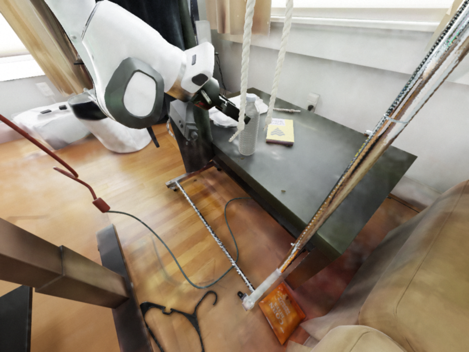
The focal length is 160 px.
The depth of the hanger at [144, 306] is 0.647 m.
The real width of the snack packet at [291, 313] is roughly 0.132 m.
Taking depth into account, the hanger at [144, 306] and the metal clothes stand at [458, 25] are 0.977 m apart.
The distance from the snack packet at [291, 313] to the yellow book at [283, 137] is 0.673 m.
